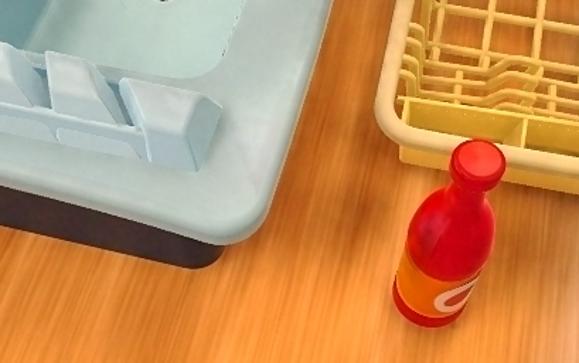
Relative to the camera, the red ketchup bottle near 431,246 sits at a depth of twenty-eight centimetres.
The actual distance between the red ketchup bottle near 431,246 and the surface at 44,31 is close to twenty-two centimetres.
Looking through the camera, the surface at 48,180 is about twenty-seven centimetres away.
